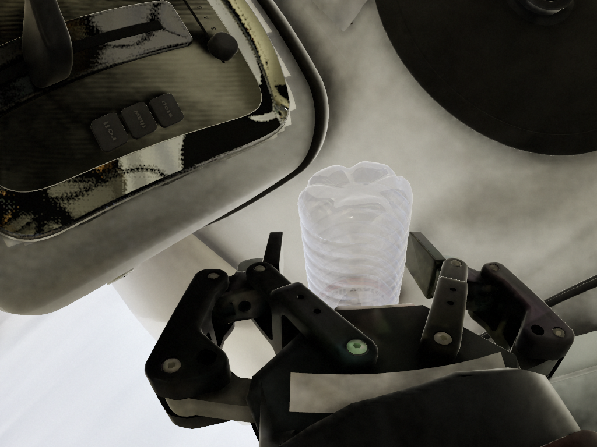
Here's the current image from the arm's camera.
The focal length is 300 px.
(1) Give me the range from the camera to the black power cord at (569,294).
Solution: 10.0 cm
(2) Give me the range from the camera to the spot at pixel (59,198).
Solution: 6.7 cm
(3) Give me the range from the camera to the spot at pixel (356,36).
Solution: 13.3 cm
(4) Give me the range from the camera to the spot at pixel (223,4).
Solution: 11.7 cm
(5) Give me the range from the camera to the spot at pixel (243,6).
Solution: 11.7 cm
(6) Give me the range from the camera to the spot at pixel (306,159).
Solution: 16.2 cm
